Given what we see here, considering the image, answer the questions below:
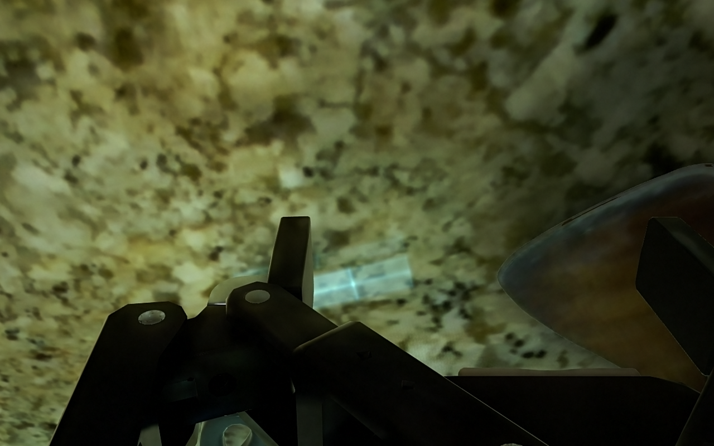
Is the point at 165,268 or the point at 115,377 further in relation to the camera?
the point at 165,268

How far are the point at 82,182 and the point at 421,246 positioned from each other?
0.113 metres

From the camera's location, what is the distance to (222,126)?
0.608 ft

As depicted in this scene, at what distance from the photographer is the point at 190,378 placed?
111 mm

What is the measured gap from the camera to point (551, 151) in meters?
0.199

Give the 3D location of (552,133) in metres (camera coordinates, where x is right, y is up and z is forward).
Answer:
(0.062, 0.028, 0.195)

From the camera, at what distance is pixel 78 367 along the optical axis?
0.239m

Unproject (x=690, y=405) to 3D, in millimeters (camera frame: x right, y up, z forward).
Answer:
(50, -27, 93)

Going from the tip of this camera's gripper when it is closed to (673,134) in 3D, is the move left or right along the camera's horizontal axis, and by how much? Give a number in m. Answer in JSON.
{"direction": "right", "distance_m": 0.070}

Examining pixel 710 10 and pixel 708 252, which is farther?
pixel 710 10

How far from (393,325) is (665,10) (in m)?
0.139

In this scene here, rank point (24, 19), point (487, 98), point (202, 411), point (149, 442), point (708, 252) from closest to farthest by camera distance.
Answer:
point (149, 442) → point (202, 411) → point (708, 252) → point (24, 19) → point (487, 98)

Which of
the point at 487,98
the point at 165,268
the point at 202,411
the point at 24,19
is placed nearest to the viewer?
the point at 202,411

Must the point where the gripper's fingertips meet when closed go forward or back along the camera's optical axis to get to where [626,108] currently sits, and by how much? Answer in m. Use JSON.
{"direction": "forward", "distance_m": 0.019}

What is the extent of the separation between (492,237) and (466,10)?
8.1 cm

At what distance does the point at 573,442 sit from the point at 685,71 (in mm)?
144

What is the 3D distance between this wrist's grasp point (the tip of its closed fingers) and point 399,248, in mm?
48

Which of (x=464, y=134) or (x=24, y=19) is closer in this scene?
(x=24, y=19)

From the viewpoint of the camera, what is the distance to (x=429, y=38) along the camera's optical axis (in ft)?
0.572

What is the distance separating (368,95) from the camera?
0.183 metres

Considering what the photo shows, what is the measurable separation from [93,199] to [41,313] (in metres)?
0.056

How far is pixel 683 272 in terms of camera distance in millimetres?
140

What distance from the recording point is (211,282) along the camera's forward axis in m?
0.220

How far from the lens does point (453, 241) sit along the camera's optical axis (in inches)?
8.55

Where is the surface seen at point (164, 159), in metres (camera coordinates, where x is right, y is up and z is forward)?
(-0.059, 0.019, 0.190)

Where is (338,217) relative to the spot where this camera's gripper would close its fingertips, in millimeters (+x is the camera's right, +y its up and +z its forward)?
(-37, 4, 35)

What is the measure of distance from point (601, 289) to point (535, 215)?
35mm
